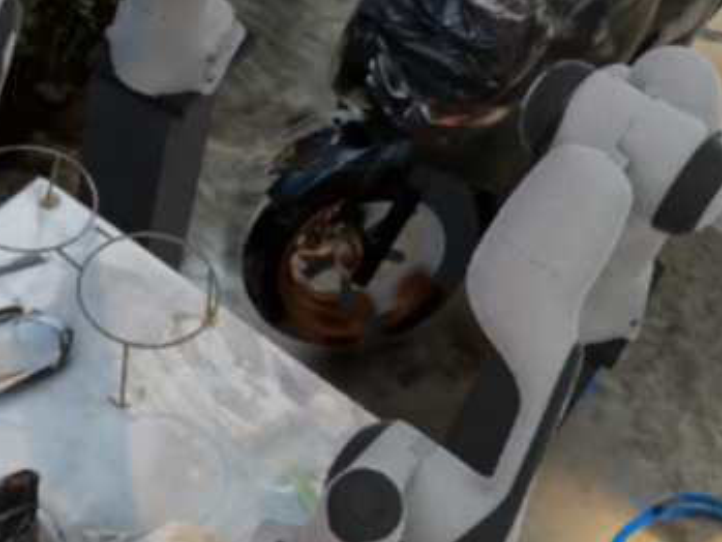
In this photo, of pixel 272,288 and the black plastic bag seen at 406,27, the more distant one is pixel 272,288.
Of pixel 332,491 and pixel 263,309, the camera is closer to pixel 332,491.
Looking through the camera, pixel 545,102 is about 1.3 m away.
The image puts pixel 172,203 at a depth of 2.2 m.
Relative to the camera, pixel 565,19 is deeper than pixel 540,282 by 0.9 m.
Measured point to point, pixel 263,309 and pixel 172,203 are 0.5 m apart.
